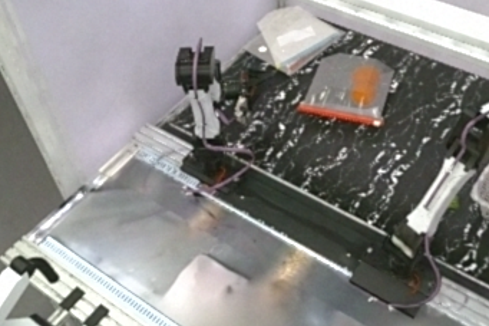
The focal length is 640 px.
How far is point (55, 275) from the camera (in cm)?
147.2
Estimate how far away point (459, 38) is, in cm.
73.2
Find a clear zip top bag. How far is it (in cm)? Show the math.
Position in the image: (326, 89)
Edges: (312, 79), (387, 94)
Size in the image = sqrt((387 - 312)**2 + (94 - 79)**2) = 76 px
True size ~ 24.4 cm
Distance from the camera = focal length * true size / size in the image = 640 * 24.4 / 76 = 205.5 cm
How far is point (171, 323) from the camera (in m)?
1.604
